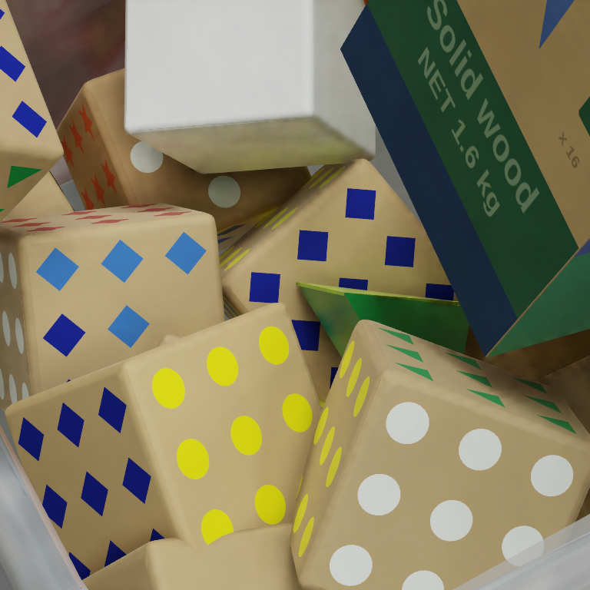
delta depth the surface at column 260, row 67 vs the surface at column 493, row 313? 9.0 centimetres
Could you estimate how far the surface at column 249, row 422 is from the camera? 53.6 centimetres
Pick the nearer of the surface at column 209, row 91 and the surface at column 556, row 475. the surface at column 556, row 475
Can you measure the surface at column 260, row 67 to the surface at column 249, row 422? 10.7 centimetres
